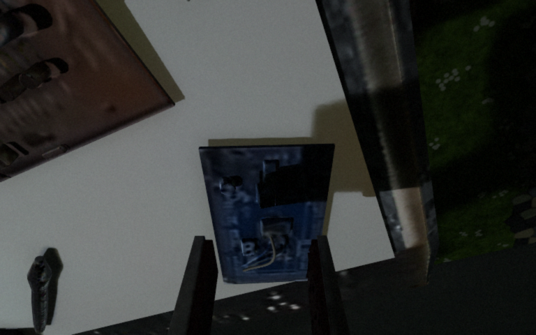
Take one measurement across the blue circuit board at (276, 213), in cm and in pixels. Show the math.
Real span ≈ 5.4 cm
Edges: (210, 215), (325, 212)
Span in pixels = √((325 - 210)² + (215 - 212)²) = 115 px
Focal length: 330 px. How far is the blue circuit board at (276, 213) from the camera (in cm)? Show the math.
Depth = focal length · real span / span in pixels = 330 · 5.4 / 115 = 15.5 cm
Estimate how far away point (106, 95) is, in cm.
11.5
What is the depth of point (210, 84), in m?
0.118
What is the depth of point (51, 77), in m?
0.109
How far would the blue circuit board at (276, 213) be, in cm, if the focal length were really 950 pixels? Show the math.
Depth = focal length · real span / span in pixels = 950 · 5.4 / 115 = 44.6 cm
